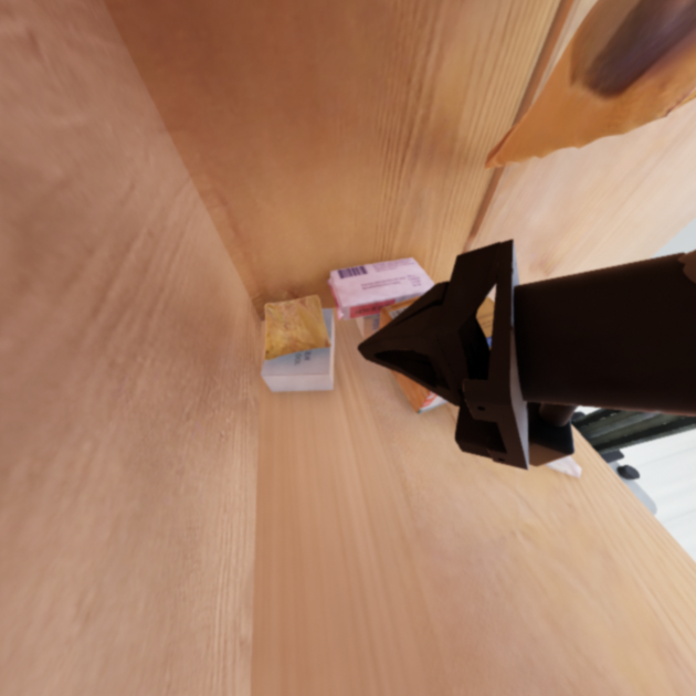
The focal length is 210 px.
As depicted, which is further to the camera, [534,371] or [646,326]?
[534,371]

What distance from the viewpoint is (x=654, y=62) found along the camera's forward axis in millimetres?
69

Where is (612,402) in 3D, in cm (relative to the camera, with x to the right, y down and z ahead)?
(9.8, 1.9, 7.4)

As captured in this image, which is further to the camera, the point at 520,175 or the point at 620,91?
the point at 520,175

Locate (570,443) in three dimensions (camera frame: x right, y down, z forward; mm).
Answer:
(135, 55, 121)

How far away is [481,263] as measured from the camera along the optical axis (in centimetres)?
11.1

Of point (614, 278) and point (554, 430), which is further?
point (554, 430)

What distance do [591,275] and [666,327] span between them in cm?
2.8

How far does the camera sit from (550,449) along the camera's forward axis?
12.4 cm

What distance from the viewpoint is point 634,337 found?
63mm

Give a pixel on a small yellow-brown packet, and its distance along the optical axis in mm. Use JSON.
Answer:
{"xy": [290, 316], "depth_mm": 220}

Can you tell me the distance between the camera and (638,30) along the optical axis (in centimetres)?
7.4

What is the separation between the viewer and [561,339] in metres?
0.074

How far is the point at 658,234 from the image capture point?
36.6 centimetres

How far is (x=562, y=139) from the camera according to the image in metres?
0.107

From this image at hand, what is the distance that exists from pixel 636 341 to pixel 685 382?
0.016 meters

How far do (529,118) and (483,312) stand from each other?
0.417 ft

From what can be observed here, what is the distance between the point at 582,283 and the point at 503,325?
0.107 feet
